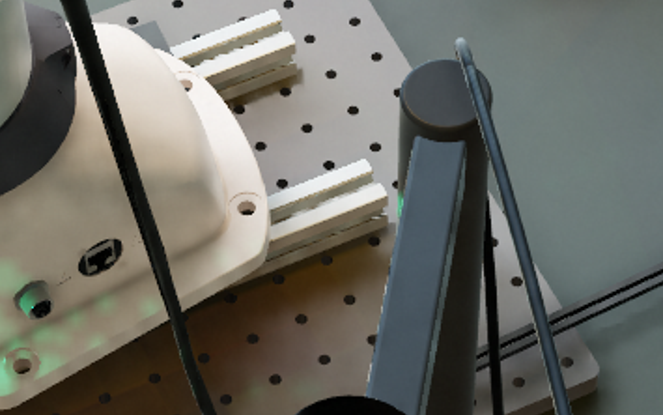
Compute the norm of the vector from pixel (49,292) to pixel (271,357). (Unit: metres)

0.12 m.

Depth to pixel (133,71), please. (Unit: metres)

1.42 m.

Estimate how far from the lens pixel (314,68) is. (Unit: metres)

1.56 m.

Work out how far pixel (613,131) is from the camera's viewpoint. (Unit: metres)

1.55 m.

What's the z-distance of pixel (269,402) from the camera? (Unit: metres)

1.44 m.

